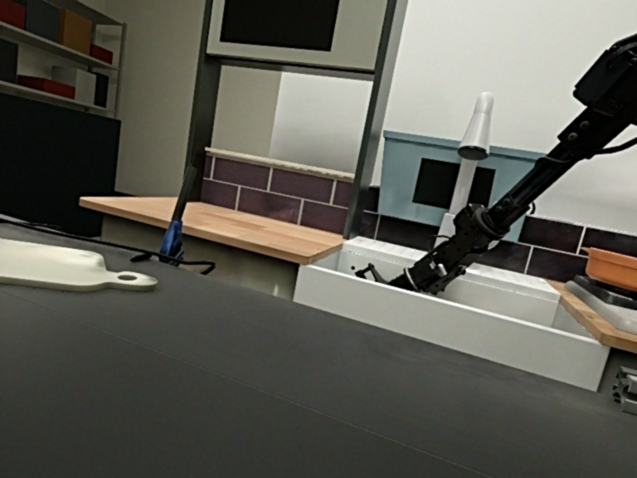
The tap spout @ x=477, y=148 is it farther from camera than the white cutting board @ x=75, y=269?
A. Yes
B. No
A.
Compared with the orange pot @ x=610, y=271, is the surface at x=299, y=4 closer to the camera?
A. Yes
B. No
B.
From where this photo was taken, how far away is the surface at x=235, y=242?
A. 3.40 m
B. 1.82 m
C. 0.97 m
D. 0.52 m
D.
